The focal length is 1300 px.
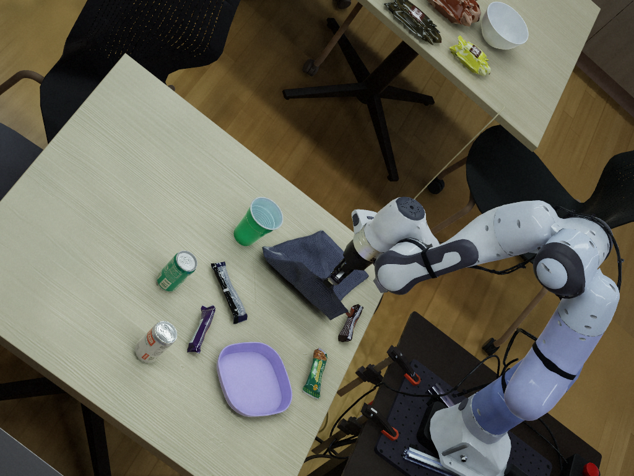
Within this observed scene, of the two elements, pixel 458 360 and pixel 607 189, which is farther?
pixel 607 189

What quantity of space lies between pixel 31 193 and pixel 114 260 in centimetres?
24.1

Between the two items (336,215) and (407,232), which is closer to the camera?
(407,232)

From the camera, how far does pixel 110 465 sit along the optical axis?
353.4 cm

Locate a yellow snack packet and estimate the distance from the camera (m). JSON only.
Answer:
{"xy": [483, 69], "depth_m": 4.120}

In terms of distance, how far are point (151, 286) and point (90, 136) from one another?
40.9 centimetres

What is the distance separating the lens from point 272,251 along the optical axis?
3252 mm

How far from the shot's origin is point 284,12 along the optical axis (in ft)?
16.025

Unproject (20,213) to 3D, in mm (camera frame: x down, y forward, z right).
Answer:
(-55, 2918, -663)

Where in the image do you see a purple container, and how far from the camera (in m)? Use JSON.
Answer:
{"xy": [265, 377], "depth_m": 3.056}

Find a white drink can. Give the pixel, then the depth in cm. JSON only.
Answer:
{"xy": [148, 351], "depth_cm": 285.9}

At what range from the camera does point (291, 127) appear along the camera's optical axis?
4594 mm

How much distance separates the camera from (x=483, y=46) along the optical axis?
4247mm

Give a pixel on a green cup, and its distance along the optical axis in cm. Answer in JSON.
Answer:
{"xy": [251, 229], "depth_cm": 316.3}

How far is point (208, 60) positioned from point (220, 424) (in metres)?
1.155

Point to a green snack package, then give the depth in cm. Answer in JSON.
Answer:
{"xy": [312, 382], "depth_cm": 310.3}

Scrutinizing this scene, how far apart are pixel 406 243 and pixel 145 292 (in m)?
0.613

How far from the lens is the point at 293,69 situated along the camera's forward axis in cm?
475.4

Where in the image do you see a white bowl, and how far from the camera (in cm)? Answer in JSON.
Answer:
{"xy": [509, 27], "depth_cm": 431.9}

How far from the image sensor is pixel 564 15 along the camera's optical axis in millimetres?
4613

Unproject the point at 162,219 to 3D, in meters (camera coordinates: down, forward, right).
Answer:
(-0.044, 3.131, -0.371)

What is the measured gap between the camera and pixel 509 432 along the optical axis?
3.259 meters

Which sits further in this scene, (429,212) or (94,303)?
(429,212)
